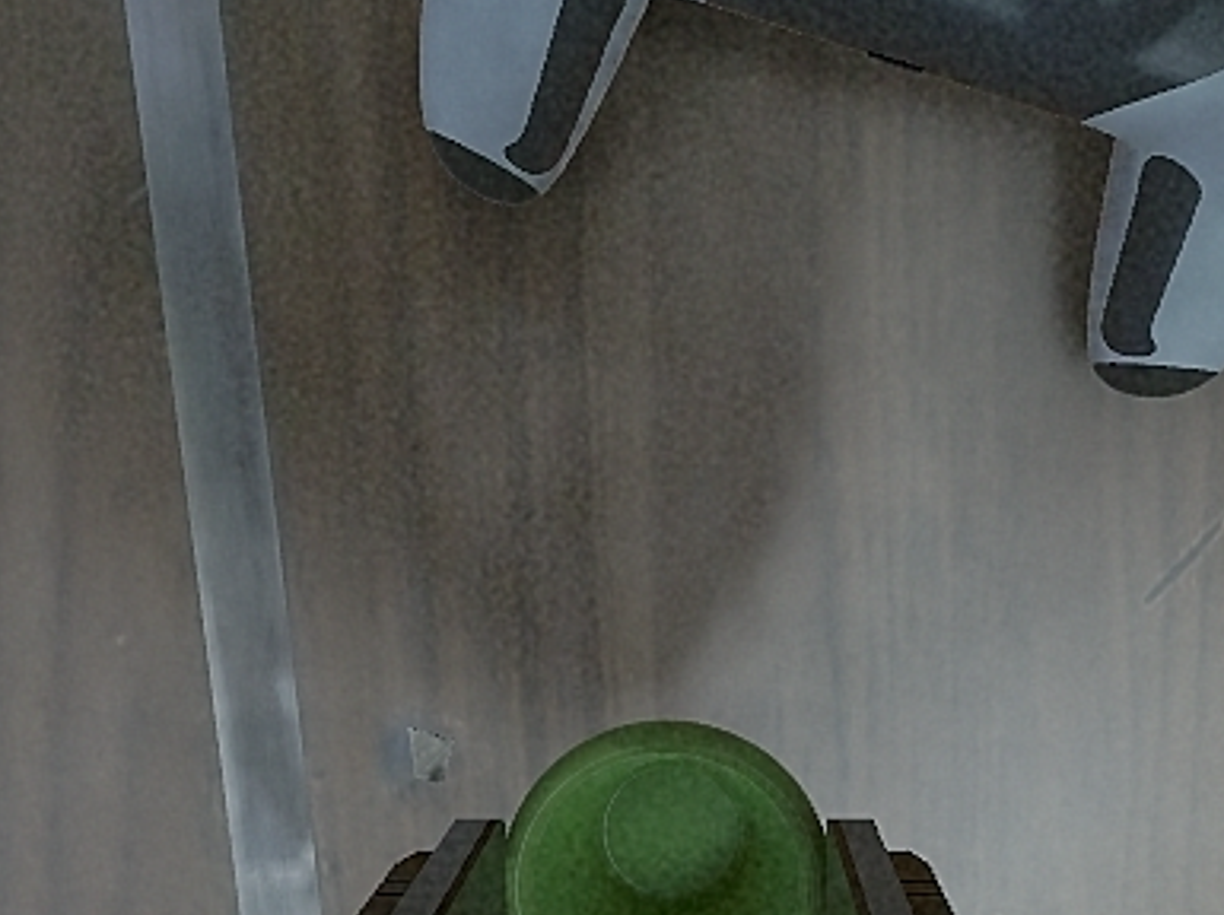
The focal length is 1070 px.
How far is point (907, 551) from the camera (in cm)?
22.1
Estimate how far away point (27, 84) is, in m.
0.203
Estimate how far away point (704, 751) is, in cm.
15.8
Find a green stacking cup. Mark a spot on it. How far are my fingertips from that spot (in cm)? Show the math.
Where the fingertips would meet: at (665, 890), depth ≈ 15.8 cm
Green stacking cup: at (634, 878), depth ≈ 18.6 cm
Forward = object depth - fingertip depth = 18.6 - 15.8 = 2.8 cm
Right of the fingertips ≈ -0.7 cm
Down from the fingertips ≈ 0.6 cm
Distance = √(forward² + right² + down²) = √(2.8² + (-0.7)² + 0.6²) = 2.9 cm
